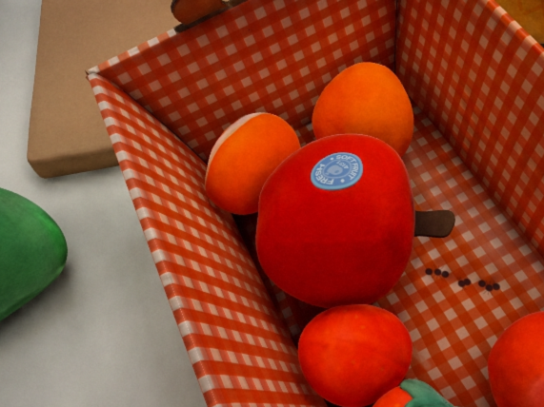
* **the large red toy apple width, estimated:** 0.08 metres
